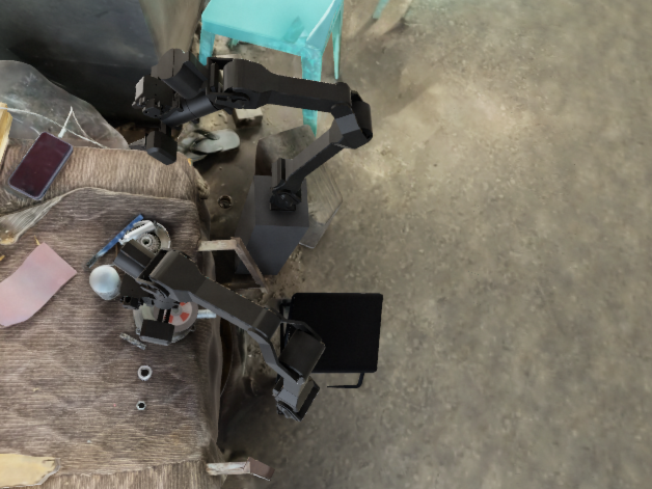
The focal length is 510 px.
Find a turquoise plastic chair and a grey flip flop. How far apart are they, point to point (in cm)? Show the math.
Turquoise plastic chair: pixel (304, 22), depth ~ 148.0 cm
Grey flip flop: pixel (197, 147), depth ~ 179.0 cm
Offset across the image ~ 45.0 cm
Depth offset = 179.0 - 148.0 = 31.0 cm
Total distance = sqrt(offset across the image**2 + depth offset**2) = sqrt(45.0**2 + 31.0**2) = 54.6 cm
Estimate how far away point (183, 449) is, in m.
1.08
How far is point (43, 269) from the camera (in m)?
1.15
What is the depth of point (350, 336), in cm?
144.7
